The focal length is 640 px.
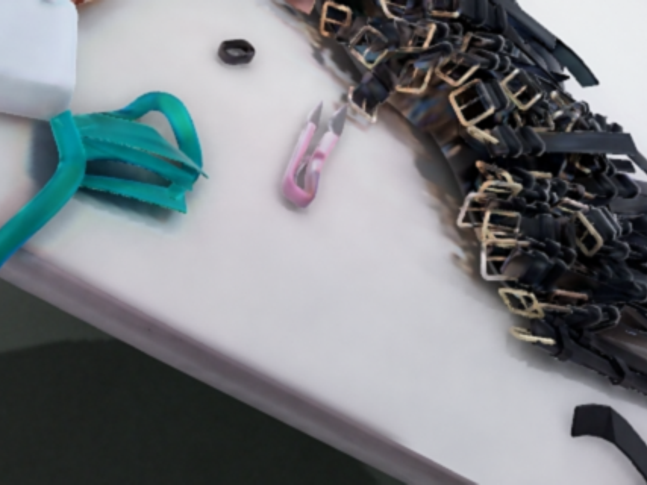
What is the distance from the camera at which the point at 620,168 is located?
1.748ft

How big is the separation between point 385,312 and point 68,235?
0.172 m

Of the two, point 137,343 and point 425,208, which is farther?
point 425,208

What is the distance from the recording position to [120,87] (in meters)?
0.363

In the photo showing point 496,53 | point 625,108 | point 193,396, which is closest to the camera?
point 496,53

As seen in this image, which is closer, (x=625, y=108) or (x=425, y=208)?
(x=425, y=208)

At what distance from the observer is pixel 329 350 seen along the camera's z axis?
33.0 centimetres

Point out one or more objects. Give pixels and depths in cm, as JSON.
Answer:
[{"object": "teal fabric strip", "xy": [11, 237], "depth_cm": 27.0}, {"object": "pink thread snips", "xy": [331, 137], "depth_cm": 40.6}]

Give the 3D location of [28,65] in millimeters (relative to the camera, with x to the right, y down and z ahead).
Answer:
(-142, -85, 305)

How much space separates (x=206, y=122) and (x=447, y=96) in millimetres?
174

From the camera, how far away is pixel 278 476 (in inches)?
43.36

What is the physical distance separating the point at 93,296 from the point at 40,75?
110mm

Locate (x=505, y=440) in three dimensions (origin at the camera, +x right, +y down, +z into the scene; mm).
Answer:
(99, 107, 351)

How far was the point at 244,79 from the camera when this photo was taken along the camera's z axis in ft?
1.367

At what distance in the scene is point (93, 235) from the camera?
0.996 feet

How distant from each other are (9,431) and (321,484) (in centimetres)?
52.1

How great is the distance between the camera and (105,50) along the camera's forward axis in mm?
374

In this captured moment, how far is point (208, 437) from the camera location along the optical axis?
1.083 meters
